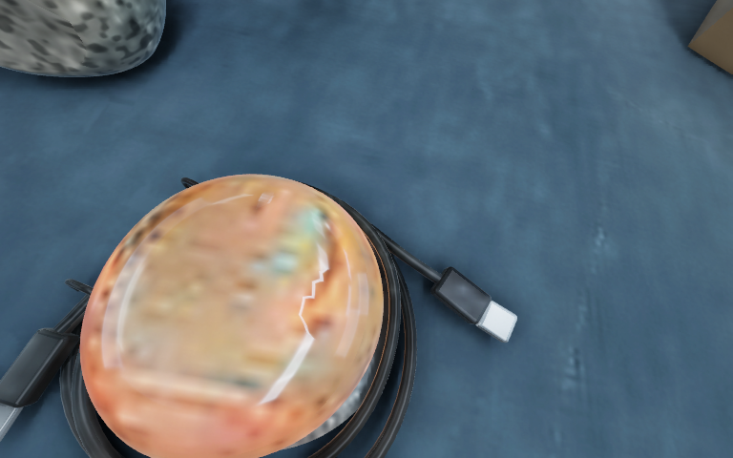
Who's closer to the camera, the surface at (521, 127) or the surface at (337, 428)?
Answer: the surface at (337, 428)
Tell me: the surface at (633, 365) or the surface at (554, 153), which is nearer the camera?
Answer: the surface at (633, 365)
Depth of the black coiled cable at pixel (478, 311) from the viewer?
Answer: approximately 9.4 centimetres
which is nearer, the surface at (446, 344) or the surface at (178, 110)
Answer: the surface at (446, 344)
Depth reading at the surface at (429, 99)?
Answer: approximately 13.8 centimetres
Give the 3D distance separating the black coiled cable at pixel (478, 311) and the surface at (633, 365).
Answer: approximately 7.3 centimetres
